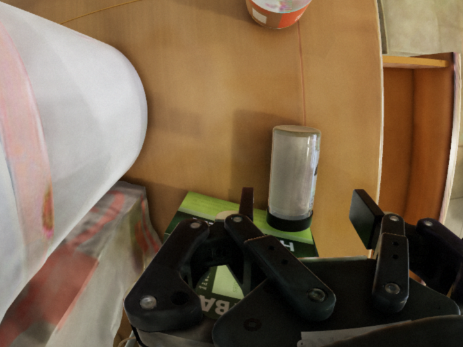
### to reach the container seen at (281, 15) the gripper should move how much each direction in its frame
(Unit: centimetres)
Go 1.3 centimeters left, 12.4 centimeters up and 4.3 centimeters forward.

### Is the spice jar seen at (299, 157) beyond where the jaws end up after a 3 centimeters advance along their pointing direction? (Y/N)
Y

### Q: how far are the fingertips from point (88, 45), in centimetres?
My estimate: 18.6 centimeters.

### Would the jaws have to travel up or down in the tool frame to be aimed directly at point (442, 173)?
In the tool frame, pointing straight at point (442, 173) requires the gripper to move down.

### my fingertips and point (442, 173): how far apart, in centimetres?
Around 38.3 centimeters to point (442, 173).

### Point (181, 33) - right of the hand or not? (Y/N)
N

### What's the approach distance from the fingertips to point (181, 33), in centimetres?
Approx. 9.8 centimeters.

